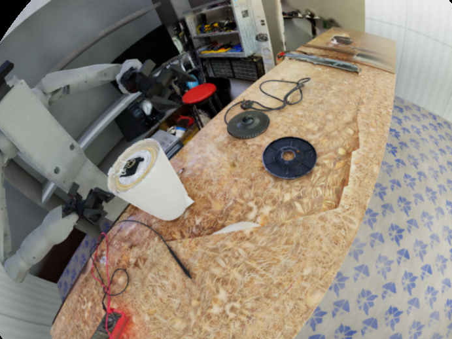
Q: Compute the norm of the vector from the red stool at x=190, y=99 to the black base plate at x=302, y=163.
A: Looks like 132.0 centimetres.
Q: Is the black kettle power stand at x=245, y=125 nearer the camera than the white kettle at x=156, y=178, or is it the reverse?
A: The white kettle is closest.
Q: Planning a pinch grasp: is the black base plate at x=302, y=163 narrower than the 20 centimetres finger gap?
A: yes
Q: What's the depth of the red stool at x=190, y=99 in this frame?
A: Close to 149.0 centimetres.
